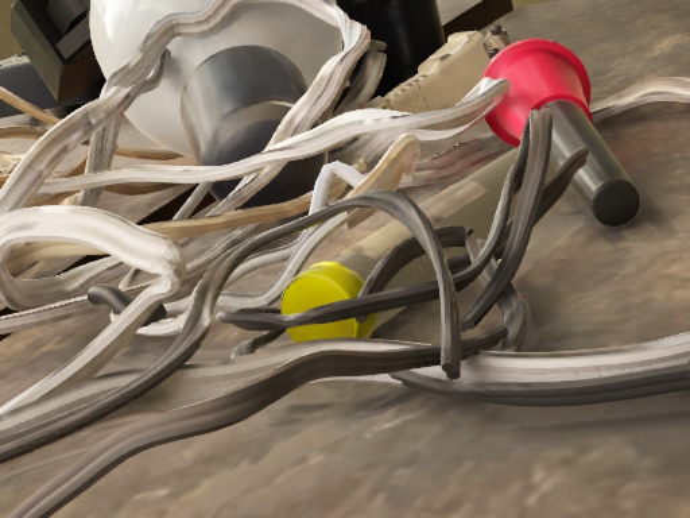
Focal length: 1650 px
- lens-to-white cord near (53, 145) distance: 440 mm
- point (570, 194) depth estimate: 425 mm
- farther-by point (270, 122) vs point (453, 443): 191 mm
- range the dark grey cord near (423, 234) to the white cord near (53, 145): 162 mm
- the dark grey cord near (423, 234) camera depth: 310 mm
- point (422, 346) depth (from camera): 288 mm
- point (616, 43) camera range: 647 mm
